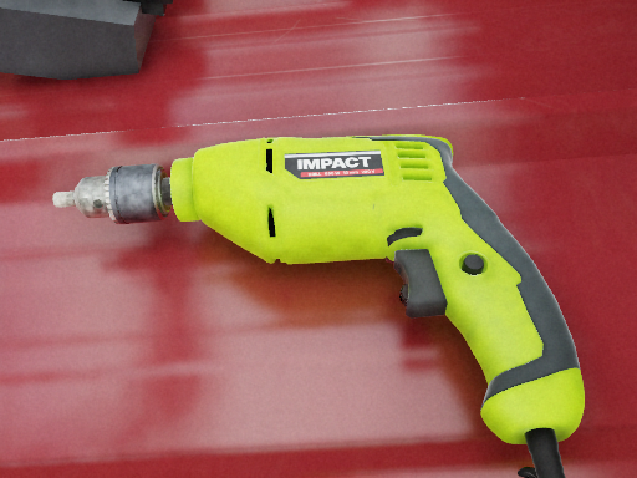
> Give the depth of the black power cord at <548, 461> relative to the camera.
approx. 236 millimetres
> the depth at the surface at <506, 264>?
approx. 294 millimetres
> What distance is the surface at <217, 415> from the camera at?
approx. 305 millimetres
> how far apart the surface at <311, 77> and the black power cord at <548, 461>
approx. 365 millimetres
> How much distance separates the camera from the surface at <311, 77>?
approx. 488 millimetres
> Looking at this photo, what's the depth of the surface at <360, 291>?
approx. 349 millimetres
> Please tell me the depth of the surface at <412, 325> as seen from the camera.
approx. 330 millimetres
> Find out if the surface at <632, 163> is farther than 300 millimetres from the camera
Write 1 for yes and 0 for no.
1
